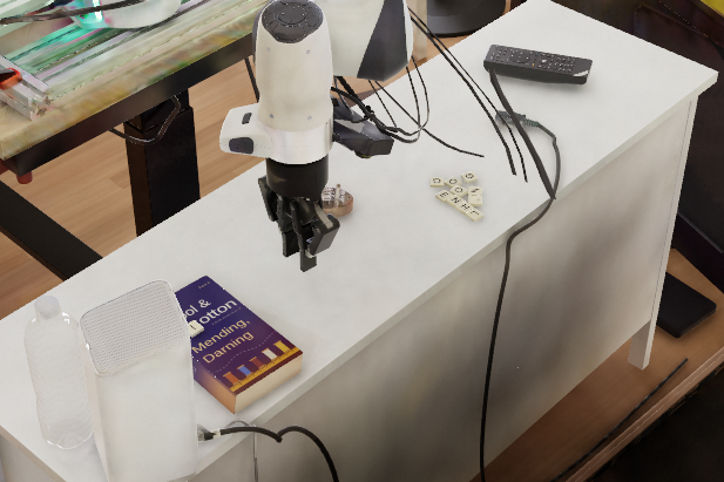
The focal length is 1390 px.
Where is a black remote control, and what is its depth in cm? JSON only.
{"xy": [563, 72], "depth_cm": 213.3}
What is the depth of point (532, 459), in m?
2.372
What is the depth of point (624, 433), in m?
2.397
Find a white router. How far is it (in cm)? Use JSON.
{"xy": [142, 367], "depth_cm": 140.8}
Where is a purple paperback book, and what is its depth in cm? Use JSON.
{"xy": [239, 345], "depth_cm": 166.7}
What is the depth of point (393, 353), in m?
1.810
